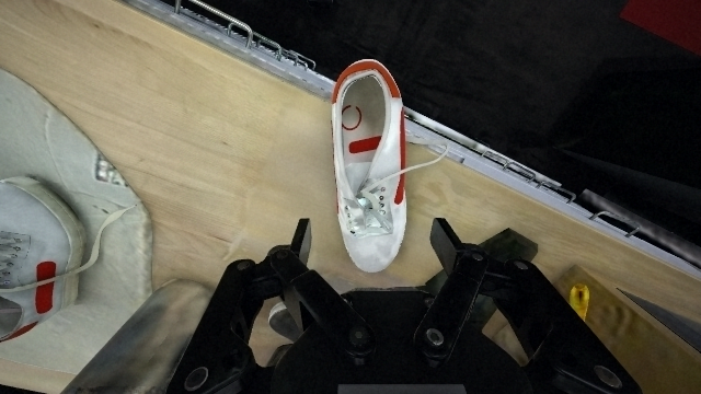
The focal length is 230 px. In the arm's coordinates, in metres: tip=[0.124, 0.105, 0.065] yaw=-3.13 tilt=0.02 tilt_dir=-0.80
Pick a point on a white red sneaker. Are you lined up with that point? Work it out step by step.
White red sneaker: pixel (359, 88)
Where the gripper would land: (366, 192)
Gap right in the image ≈ -0.007 m
Gap up in the image ≈ 0.092 m
Image right, in the arm's axes = (cos(yaw), sin(yaw)) = (cos(-3.13), sin(-3.13)) = (-1.000, -0.012)
Image up, in the arm's axes = (-sin(yaw), cos(yaw)) = (0.012, -1.000)
Move = gap right * image right + gap up * image up = -0.007 * (-1.000, -0.012) + 0.092 * (0.012, -1.000) = (0.008, -0.092) m
Goal = tip + move = (0.124, 0.105) + (0.008, -0.092) = (0.132, 0.013) m
Length of the move = sqrt(0.008^2 + (-0.092)^2) = 0.092 m
Lined up (within 0.02 m)? 0.092 >= 0.02, so no
